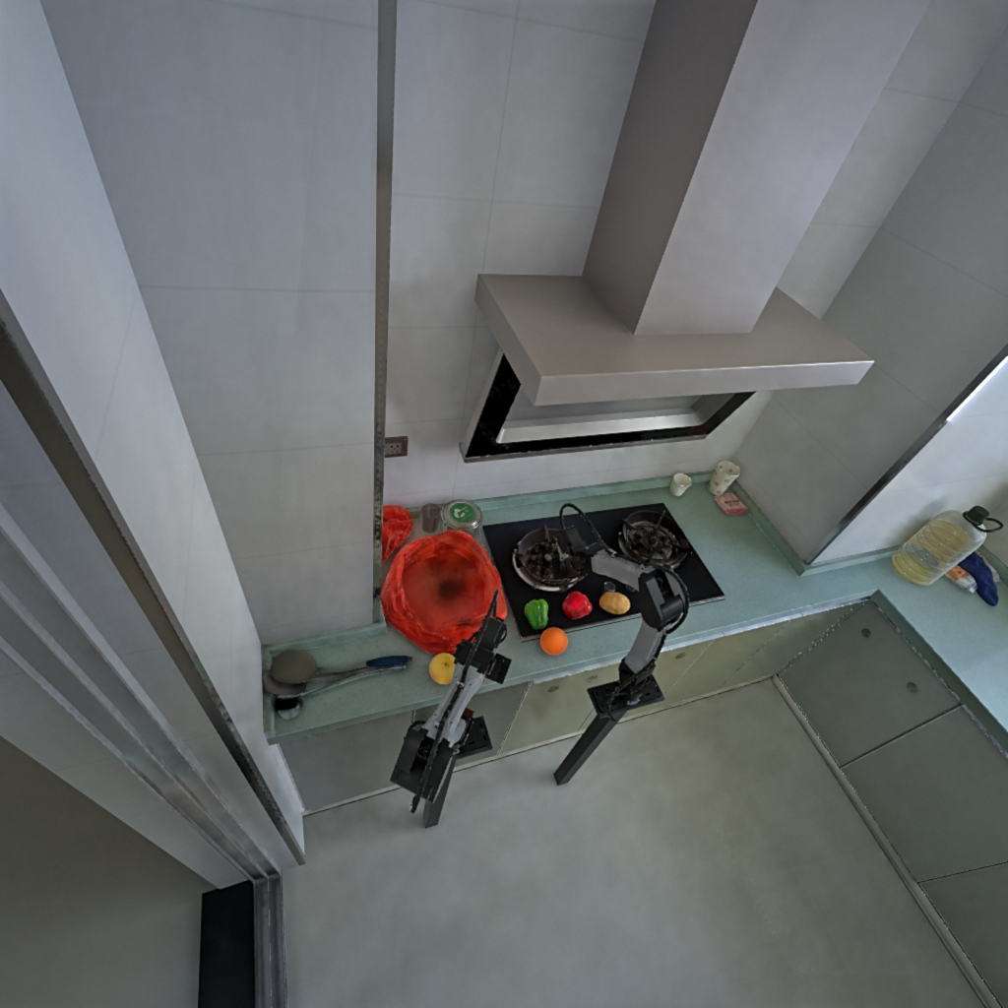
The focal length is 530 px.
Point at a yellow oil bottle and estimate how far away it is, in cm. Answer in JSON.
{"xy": [937, 551], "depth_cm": 188.1}
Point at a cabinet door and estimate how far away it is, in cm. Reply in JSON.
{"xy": [723, 653], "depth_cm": 197.7}
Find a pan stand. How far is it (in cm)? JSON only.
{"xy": [541, 535], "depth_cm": 179.3}
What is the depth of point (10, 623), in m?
0.559
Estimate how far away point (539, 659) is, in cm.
154.1
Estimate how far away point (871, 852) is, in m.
2.074
